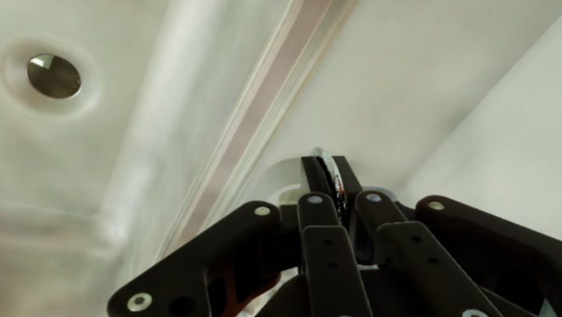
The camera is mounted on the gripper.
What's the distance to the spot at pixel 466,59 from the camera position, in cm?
Close to 24.2 cm.
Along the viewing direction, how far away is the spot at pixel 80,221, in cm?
About 42.5 cm.
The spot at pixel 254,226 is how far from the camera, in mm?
Roughly 115 mm.
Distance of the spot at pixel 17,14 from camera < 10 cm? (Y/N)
N
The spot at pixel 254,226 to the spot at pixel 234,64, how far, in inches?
Best guess: 6.3 in.
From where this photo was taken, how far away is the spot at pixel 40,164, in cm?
36.9 cm.
